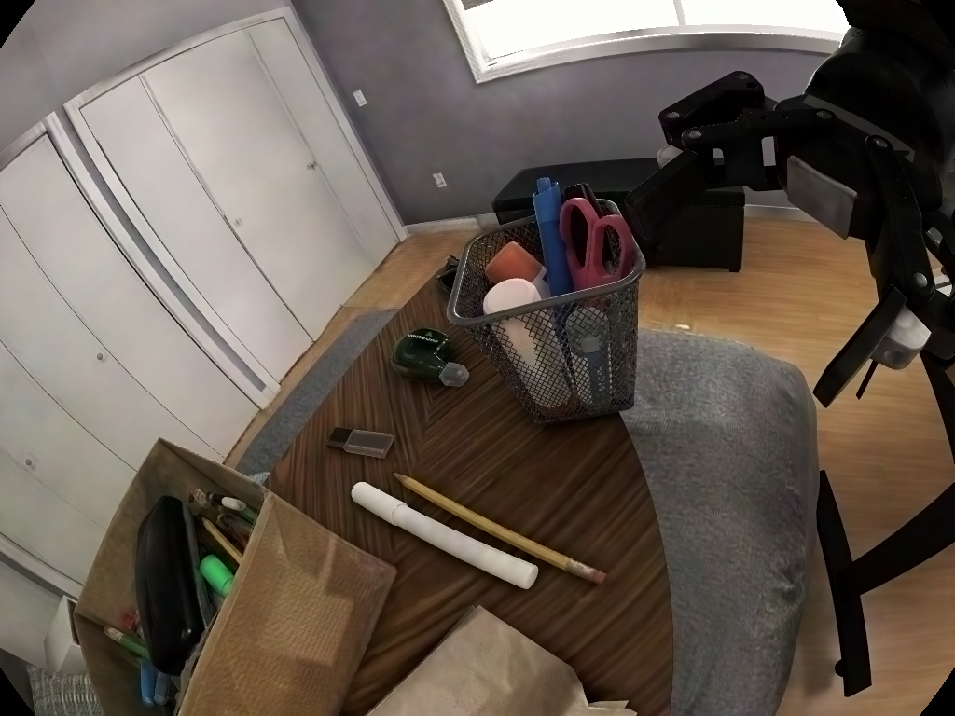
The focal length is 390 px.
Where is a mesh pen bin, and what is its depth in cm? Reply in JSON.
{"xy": [581, 411], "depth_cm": 24.2}
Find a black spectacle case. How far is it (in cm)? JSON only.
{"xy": [172, 624], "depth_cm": 14.3}
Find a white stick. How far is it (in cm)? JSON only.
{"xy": [525, 571], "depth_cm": 18.0}
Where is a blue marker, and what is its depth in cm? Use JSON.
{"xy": [557, 286], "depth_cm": 22.2}
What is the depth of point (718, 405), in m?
0.690
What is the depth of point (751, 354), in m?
0.748
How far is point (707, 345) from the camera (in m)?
0.809
